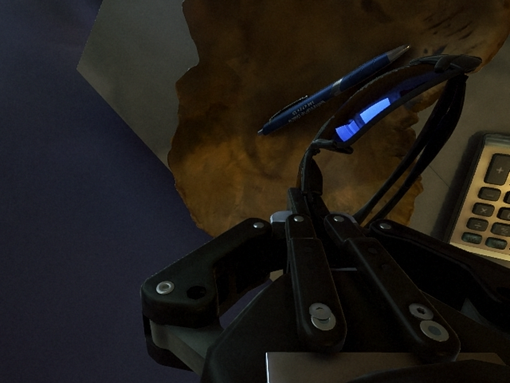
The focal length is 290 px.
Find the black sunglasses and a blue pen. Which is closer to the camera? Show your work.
Black sunglasses: at (370, 100), depth ≈ 13.0 cm
Blue pen: at (294, 113), depth ≈ 25.8 cm
Depths: 13.0 < 25.8
Answer: black sunglasses
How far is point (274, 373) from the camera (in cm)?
6.1
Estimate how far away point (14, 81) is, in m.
0.34
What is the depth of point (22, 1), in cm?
44.4
